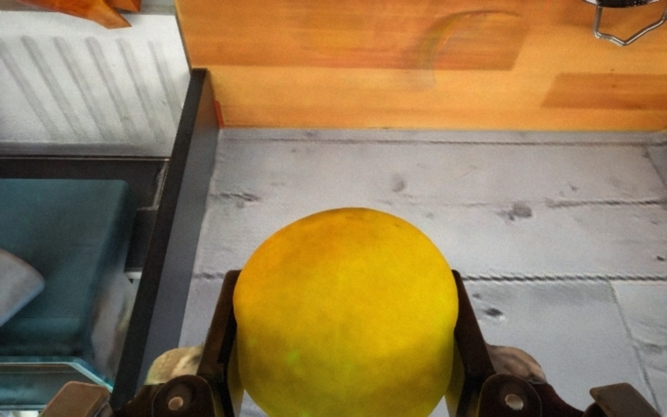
- estimated depth of the small pot located at (600, 3): 21.5 centimeters
- distance between the yellow ball located at (336, 284) and the small pot located at (600, 3): 21.1 centimeters
- the point at (371, 135) observed depth: 31.6 centimeters
- depth at the point at (515, 169): 30.1 centimeters
- depth of the yellow ball located at (336, 284): 9.7 centimeters
- range to the point at (328, 327): 9.4 centimeters
- the point at (153, 325) camera depth: 18.7 centimeters
